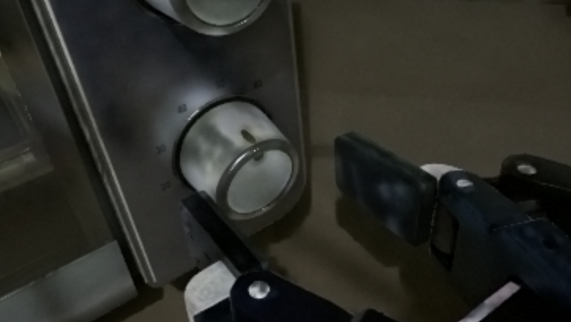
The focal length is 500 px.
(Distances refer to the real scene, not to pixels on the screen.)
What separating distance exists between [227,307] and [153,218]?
70mm

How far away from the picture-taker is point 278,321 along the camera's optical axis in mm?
95

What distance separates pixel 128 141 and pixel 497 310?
0.106m

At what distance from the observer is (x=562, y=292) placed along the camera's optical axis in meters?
0.092

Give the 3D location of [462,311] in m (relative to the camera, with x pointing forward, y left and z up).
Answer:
(0.210, -0.073, -0.062)

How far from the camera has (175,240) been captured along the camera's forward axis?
17.9 centimetres

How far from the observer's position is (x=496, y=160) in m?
0.275

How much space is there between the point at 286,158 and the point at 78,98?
63 millimetres

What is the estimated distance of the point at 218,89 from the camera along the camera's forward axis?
0.158 metres

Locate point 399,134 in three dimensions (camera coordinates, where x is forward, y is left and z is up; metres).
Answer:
(0.294, -0.067, 0.016)

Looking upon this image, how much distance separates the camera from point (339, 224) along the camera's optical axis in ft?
0.808

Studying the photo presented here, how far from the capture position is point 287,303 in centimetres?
9.8

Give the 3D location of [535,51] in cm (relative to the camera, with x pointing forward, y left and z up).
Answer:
(35.8, -18.2, 8.0)

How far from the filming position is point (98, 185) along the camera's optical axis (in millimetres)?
165

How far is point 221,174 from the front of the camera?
0.148 m
